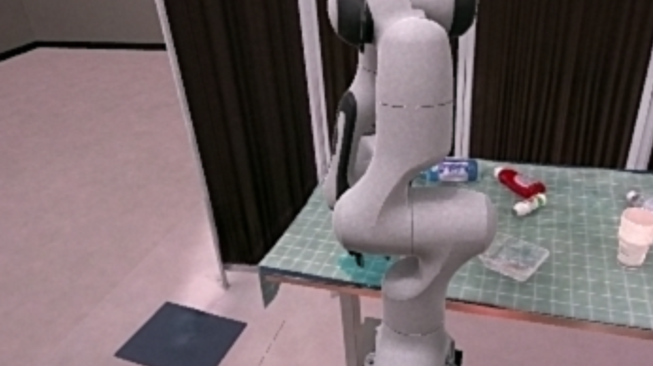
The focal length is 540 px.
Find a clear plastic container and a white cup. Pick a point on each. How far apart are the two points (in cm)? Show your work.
Clear plastic container: pixel (523, 253), depth: about 130.6 cm
White cup: pixel (631, 251), depth: about 124.7 cm
Difference in the image plane: about 23.1 cm
Depth difference = 130.6 - 124.7 = 5.9 cm
Distance = sqrt(difference in the image plane^2 + depth difference^2) = sqrt(23.1^2 + 5.9^2) = 23.8 cm
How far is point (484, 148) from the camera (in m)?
2.120
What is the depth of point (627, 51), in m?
1.745
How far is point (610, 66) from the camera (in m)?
1.787
